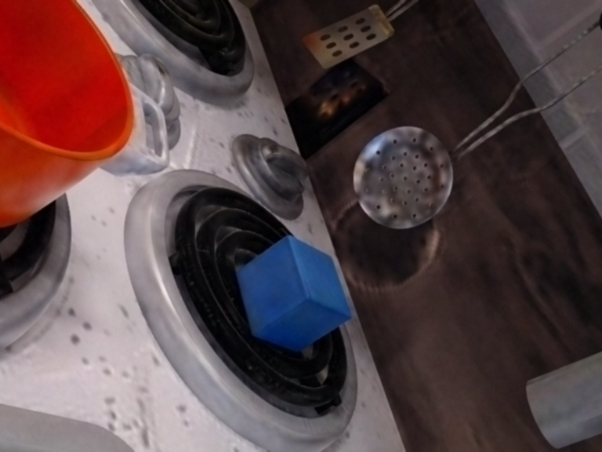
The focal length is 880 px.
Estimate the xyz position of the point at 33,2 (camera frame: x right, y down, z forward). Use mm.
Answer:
(-85, -71, 278)

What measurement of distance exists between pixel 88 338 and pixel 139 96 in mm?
82

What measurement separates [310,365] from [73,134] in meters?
0.141

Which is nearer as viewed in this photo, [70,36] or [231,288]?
[70,36]

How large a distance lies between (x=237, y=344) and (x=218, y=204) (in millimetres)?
82

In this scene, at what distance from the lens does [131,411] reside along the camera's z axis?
0.290 metres

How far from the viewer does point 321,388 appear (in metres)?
0.361

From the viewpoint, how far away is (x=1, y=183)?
0.744 feet

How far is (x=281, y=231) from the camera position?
411 millimetres

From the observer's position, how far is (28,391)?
0.259m

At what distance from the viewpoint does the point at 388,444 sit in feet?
1.373

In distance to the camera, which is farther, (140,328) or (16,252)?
(140,328)

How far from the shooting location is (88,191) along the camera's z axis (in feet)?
1.117

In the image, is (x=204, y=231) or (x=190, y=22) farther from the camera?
(x=190, y=22)

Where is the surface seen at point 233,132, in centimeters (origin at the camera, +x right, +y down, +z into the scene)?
(-3.6, -5.1, 47.9)

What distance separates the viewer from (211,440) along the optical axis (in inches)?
12.38

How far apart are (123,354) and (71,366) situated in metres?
0.026
